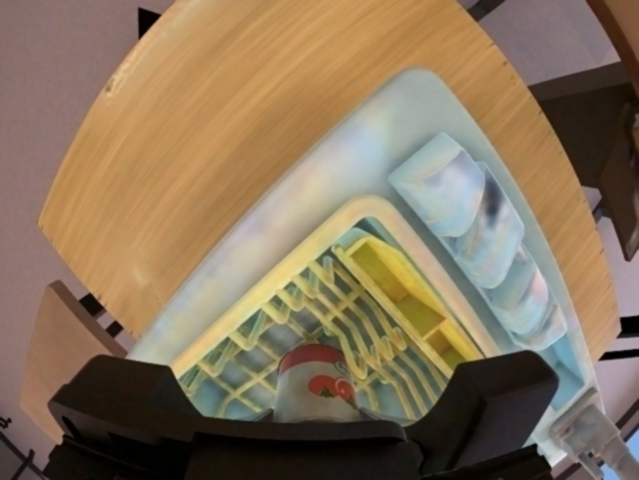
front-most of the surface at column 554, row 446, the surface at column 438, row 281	the surface at column 438, row 281
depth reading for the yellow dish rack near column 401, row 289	15.5 cm
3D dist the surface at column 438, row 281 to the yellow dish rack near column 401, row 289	4.5 cm
